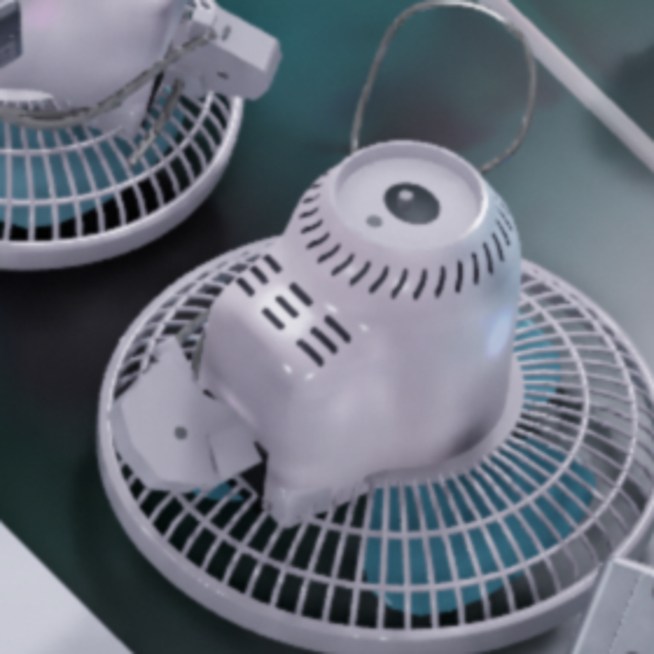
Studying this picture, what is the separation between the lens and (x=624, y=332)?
7.016 feet

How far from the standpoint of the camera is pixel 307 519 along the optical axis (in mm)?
2033

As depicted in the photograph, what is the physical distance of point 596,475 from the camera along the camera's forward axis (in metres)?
2.064

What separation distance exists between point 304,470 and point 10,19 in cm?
20.8

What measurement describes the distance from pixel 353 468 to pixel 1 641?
0.467 feet

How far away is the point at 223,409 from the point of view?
2030 mm

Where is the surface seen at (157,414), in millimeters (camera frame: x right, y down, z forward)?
(-61, 31, 2019)

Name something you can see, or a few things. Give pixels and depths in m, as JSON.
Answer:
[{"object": "white desk fan", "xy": [307, 414], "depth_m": 2.005}]

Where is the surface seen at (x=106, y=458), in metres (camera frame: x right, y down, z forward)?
(-0.082, 0.049, 2.074)

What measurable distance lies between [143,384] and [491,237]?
0.446 ft

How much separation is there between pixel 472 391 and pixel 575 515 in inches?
2.56

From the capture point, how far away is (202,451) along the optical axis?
2.022 meters

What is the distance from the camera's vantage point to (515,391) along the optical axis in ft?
6.828

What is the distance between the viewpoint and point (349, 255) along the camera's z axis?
6.559 feet

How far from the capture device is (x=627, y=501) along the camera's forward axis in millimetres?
2067
